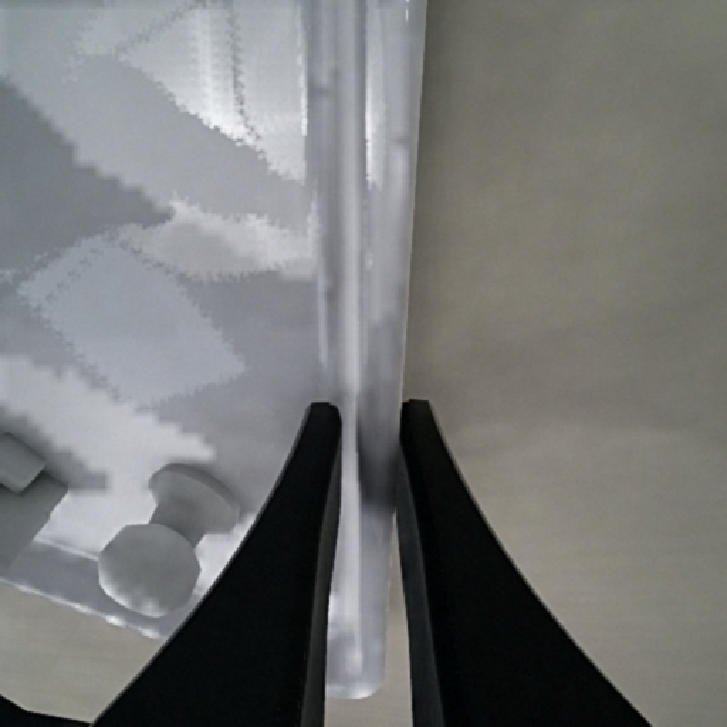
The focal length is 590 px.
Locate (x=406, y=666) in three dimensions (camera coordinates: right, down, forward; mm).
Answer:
(18, 125, 242)

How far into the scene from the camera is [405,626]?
0.219 m

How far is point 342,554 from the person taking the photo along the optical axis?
0.166 m

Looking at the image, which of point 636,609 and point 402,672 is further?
point 402,672

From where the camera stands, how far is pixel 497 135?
0.311 ft

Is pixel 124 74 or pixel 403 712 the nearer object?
pixel 124 74

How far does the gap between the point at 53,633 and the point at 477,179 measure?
41.2 cm

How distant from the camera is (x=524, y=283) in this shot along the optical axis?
4.36 inches

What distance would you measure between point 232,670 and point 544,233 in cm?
8.3

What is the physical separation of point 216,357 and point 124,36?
6.3 cm

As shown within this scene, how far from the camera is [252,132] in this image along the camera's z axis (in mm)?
92

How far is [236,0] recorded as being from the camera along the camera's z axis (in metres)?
0.080

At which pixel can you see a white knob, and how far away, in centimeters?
[161, 578], 14.3 centimeters

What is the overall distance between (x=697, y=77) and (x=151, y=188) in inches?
3.46

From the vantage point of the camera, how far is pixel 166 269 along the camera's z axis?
0.117 meters

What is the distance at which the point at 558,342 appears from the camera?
11.7 cm

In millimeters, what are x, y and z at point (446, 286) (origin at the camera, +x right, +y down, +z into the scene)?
(16, -15, 116)

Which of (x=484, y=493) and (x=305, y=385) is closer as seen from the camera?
(x=305, y=385)
